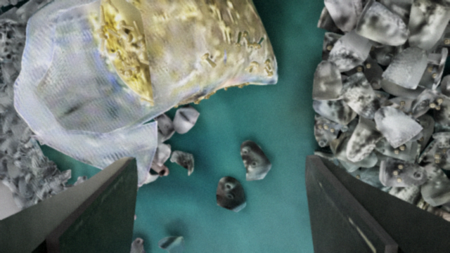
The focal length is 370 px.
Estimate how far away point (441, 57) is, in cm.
18.1
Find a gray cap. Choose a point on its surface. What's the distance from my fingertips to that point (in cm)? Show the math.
Where the fingertips would meet: pixel (223, 188), depth ≈ 14.3 cm
Gray cap: pixel (325, 76), depth ≈ 22.3 cm
Forward = object depth - fingertip depth = 22.3 - 14.3 = 8.0 cm
Right of the fingertips ≈ 6.1 cm
Down from the fingertips ≈ -5.4 cm
Distance = √(forward² + right² + down²) = √(8.0² + 6.1² + (-5.4)²) = 11.4 cm
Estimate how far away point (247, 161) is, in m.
0.309
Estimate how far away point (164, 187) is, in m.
0.384
